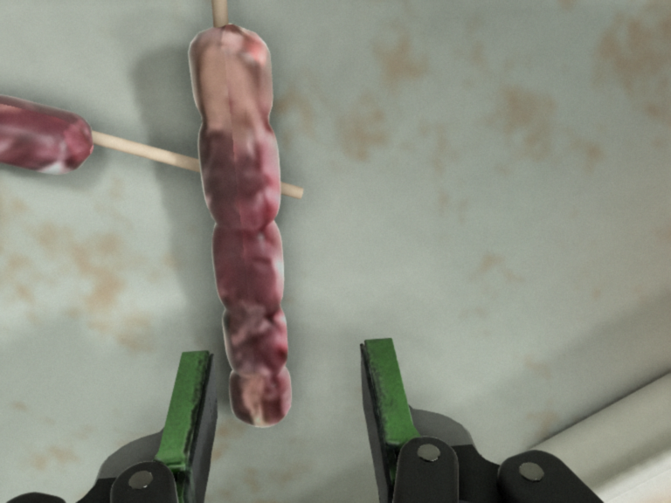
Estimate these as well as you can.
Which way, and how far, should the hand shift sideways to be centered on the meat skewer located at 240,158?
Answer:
Left: 1.2 cm
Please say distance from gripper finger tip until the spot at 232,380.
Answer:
Roughly 6.3 cm
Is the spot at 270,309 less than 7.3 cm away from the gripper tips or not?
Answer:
Yes
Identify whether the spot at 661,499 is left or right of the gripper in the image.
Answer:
Right
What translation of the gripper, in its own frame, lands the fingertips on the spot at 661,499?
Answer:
Right: 17.8 cm, down: 13.3 cm, forward: 5.7 cm
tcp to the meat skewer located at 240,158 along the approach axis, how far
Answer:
Roughly 3.5 cm
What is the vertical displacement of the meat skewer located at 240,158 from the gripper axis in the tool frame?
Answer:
Up: 5.1 cm
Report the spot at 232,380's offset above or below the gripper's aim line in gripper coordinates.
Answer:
Down: 3.8 cm
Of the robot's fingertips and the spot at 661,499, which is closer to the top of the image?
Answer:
The robot's fingertips
